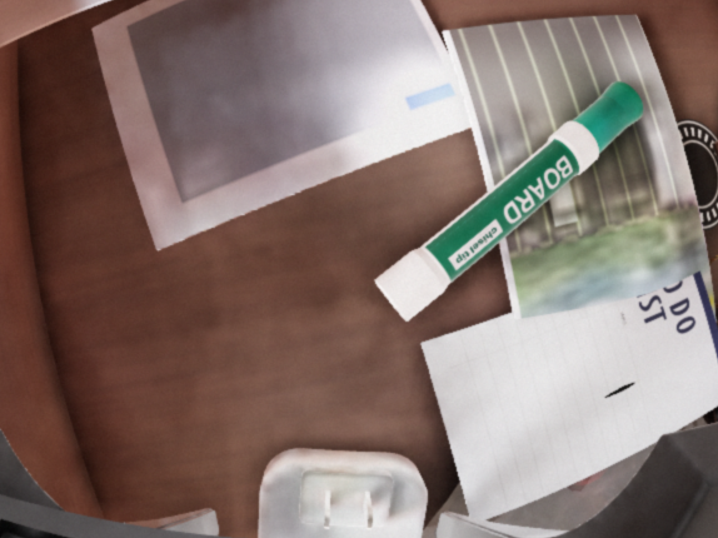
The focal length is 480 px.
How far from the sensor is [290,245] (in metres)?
0.166

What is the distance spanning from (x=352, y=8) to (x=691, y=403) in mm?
208

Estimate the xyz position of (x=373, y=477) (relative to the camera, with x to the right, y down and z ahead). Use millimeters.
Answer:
(5, 69, 148)

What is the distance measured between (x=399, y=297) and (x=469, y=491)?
0.246 ft

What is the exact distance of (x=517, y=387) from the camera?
0.162 m

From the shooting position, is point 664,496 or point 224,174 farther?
point 224,174

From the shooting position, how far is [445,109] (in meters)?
0.168

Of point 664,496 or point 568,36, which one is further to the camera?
point 568,36

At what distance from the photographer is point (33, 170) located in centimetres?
15.9

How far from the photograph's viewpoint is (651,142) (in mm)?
168

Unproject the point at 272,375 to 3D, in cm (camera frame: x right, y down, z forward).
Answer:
(-3.1, 3.8, 16.6)

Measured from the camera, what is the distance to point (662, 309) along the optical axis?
167 mm

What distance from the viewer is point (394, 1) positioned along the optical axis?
16.6cm

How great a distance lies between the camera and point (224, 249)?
0.165 m

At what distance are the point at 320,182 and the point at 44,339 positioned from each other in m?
0.124

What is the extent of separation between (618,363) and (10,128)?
25.8 cm

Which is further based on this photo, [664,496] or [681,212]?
[681,212]
